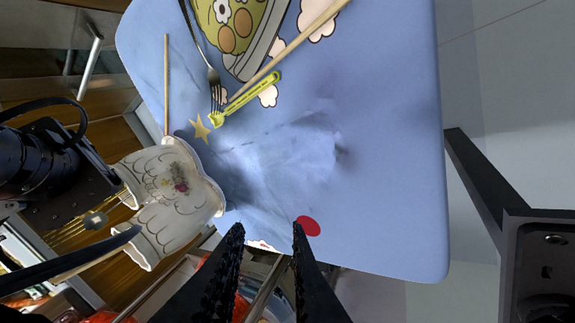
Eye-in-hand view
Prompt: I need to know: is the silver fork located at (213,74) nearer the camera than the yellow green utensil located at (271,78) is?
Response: No.

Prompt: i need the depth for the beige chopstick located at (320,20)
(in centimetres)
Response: Approximately 15.6 centimetres.

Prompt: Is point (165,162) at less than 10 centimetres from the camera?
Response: No.

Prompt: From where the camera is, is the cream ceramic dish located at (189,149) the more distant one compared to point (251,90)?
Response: Yes.

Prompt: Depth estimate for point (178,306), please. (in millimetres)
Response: Approximately 60 millimetres.

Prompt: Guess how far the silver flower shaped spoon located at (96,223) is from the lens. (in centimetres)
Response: Approximately 29.4 centimetres.

